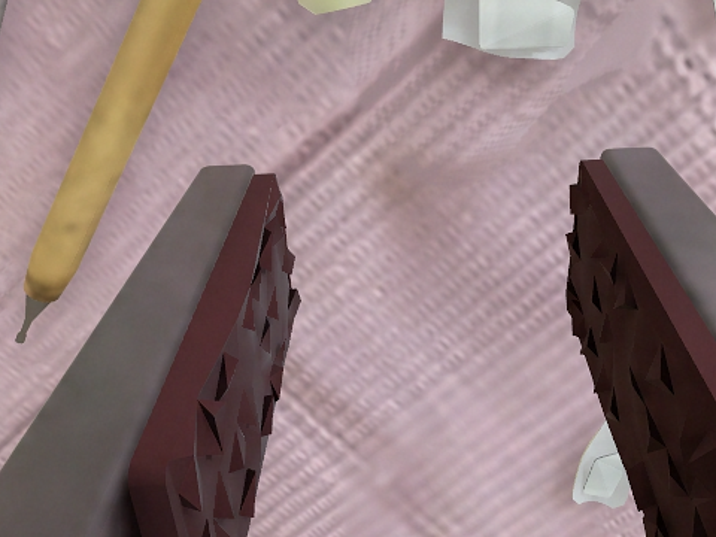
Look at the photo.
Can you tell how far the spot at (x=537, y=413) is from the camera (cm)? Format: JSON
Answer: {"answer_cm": 14.1}
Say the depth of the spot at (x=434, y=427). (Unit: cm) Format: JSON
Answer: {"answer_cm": 14.4}
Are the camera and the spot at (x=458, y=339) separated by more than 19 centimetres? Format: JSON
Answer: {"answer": false}
